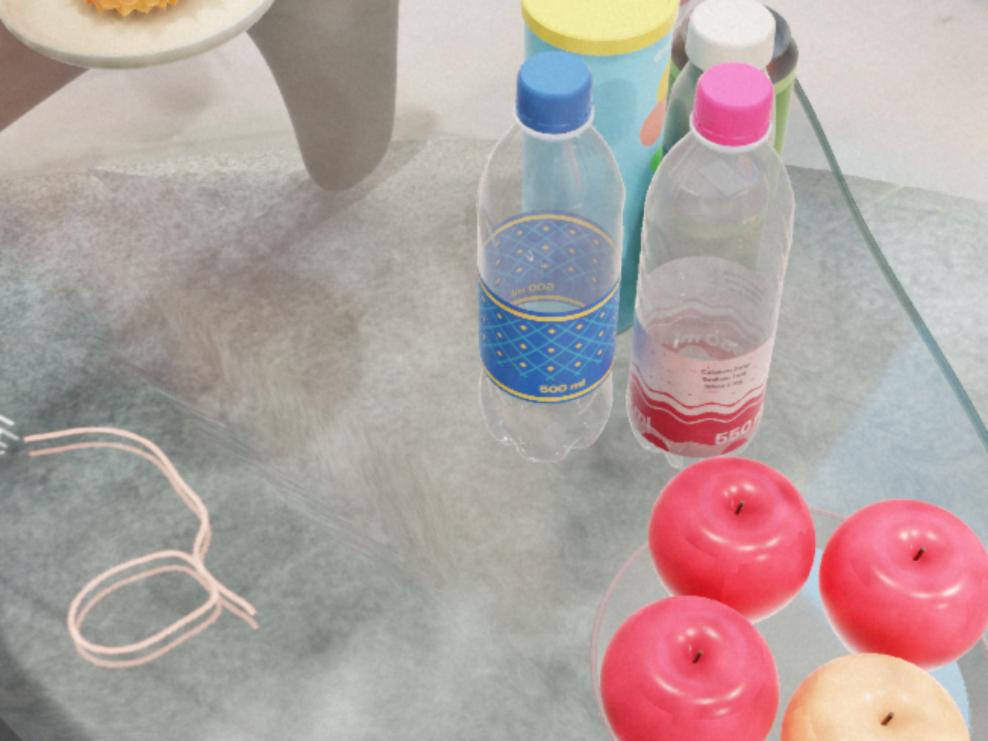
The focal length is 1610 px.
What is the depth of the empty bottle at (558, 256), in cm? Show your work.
True span: about 6.2 cm
Edges: (477, 256), (620, 256)
Span in the image = 620 - 477 = 143 px
Depth = focal length * true span / span in the image = 1610 * 6.2 / 143 = 69.8 cm
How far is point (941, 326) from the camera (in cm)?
135.5
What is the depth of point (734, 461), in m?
0.694
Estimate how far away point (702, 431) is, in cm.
74.4
